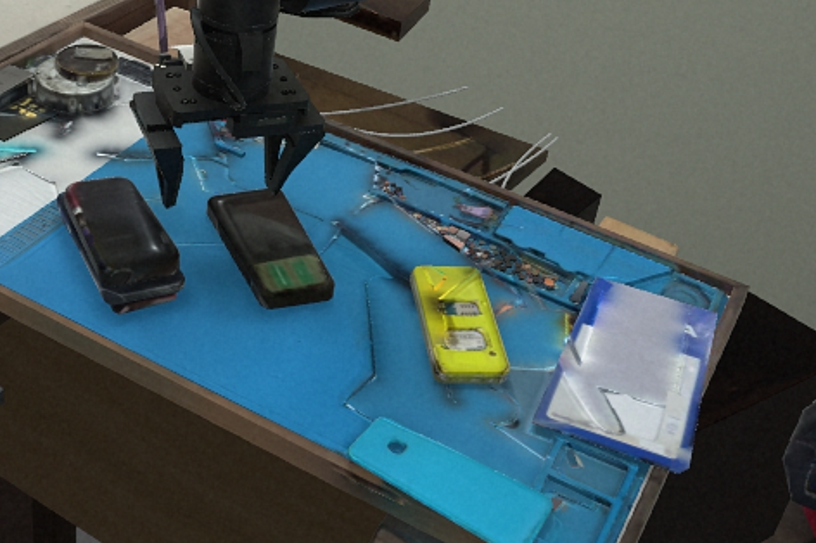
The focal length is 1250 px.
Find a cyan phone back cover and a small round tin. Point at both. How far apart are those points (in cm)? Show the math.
Cyan phone back cover: at (462, 478), depth ≈ 80.2 cm
Small round tin: at (78, 59), depth ≈ 115.6 cm
Offset in the image plane ≈ 43.4 cm
Depth offset = 115.6 − 80.2 = 35.4 cm
Distance = √(offset in the image plane² + depth offset²) = √(43.4² + 35.4²) = 56.0 cm
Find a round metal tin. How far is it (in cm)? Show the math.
Position in the image: (51, 85)
Edge pixels: (34, 77), (110, 101)
Size in the image = √((110 − 34)² + (101 − 77)²) = 80 px
Actual size ≈ 7.1 cm
Distance = focal length × actual size / size in the image = 1250 × 7.1 / 80 = 110.9 cm
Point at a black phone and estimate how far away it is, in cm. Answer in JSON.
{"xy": [268, 218], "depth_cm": 100.2}
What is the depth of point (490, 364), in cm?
89.0
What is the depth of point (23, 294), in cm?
91.8
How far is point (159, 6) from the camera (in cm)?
95.3
